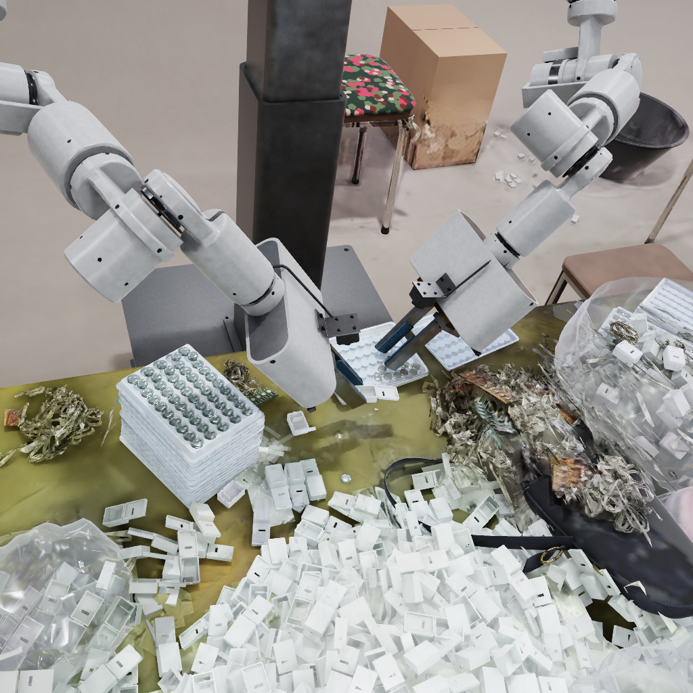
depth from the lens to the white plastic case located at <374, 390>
83.4 cm

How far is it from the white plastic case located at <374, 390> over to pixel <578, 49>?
56.2 cm

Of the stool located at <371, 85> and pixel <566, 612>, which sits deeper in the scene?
the stool located at <371, 85>

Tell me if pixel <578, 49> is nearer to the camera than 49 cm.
nope

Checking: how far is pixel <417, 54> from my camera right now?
242.3 cm

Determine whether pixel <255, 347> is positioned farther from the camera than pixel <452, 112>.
nope

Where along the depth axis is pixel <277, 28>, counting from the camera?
98.8 cm

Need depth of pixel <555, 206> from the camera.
79.8 cm

